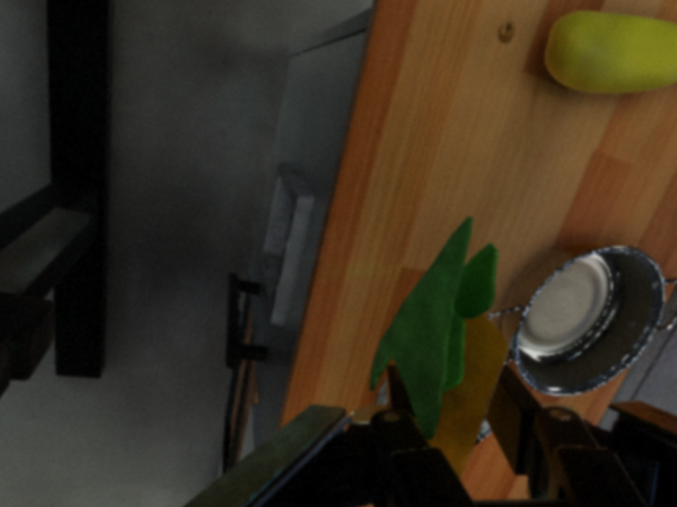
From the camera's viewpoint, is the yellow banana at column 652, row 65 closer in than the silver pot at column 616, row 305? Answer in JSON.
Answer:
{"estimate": true}
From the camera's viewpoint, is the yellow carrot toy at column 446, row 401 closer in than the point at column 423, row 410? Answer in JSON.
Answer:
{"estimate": false}
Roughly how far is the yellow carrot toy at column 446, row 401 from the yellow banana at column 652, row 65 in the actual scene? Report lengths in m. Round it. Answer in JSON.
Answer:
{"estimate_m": 0.19}
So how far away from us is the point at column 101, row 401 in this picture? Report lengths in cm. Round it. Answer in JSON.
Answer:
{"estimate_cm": 87}
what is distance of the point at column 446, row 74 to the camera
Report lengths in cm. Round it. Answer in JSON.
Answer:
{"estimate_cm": 23}
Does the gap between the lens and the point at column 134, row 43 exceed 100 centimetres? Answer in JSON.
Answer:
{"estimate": false}
